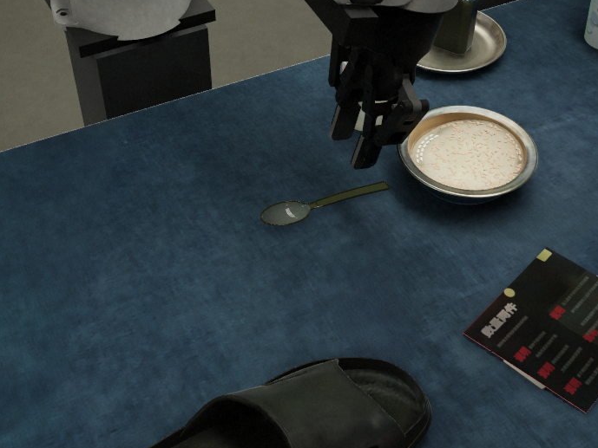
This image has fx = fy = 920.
| viewer distance to the metal bowl at column 434, row 117 | 93.3 cm |
| measured distance the spoon at column 297, row 212 to the metal bowl at column 434, row 117 | 17.7 cm |
| sensor-to-spoon at column 297, row 212 distance | 88.4 cm |
| the printed leaflet at column 555, row 338 range from camera | 77.8 cm |
| the printed leaflet at column 555, row 338 ↔ the spot at pixel column 312, row 80 distance | 41.6 cm |
| estimated depth of the spot at pixel column 312, row 80 | 103.3 cm |
